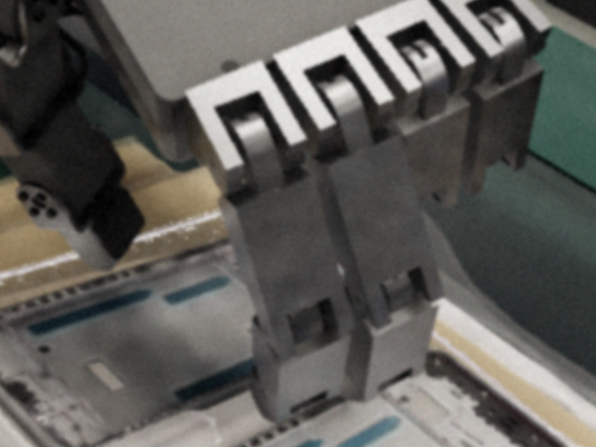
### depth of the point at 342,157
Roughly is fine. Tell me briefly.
Looks like 34 cm.

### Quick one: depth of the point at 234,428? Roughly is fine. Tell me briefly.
Close to 43 cm.

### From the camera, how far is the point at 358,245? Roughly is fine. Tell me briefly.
Around 35 cm.

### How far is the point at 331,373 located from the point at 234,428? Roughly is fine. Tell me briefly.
Straight line: 6 cm.

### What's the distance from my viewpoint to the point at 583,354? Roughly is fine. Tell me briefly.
About 94 cm.

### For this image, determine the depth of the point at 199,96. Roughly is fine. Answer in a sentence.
The camera is 33 cm from the point at 199,96.

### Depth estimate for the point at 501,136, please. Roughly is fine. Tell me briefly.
Roughly 39 cm.

